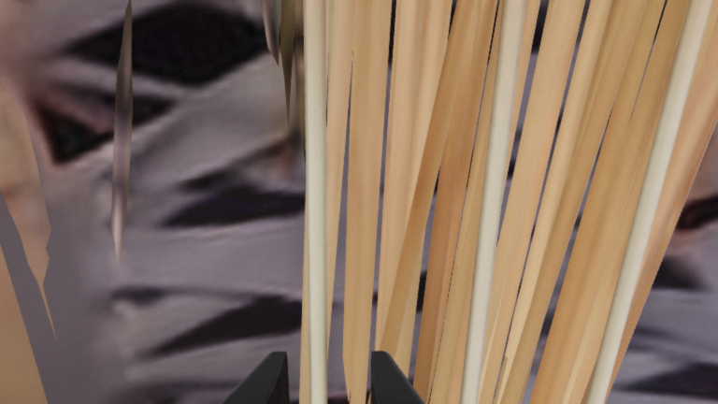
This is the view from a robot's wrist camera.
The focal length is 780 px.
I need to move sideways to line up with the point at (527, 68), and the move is 0.03 metres to the right.
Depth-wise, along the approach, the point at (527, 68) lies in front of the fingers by 0.01 metres.
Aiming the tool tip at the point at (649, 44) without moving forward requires 0.05 metres to the right and 0.06 metres up.
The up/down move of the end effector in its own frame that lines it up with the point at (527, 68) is 0.06 metres up.
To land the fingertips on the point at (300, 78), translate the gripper 0.00 metres to the left, 0.06 metres up and 0.01 metres forward.
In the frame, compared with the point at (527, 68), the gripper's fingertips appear lower.
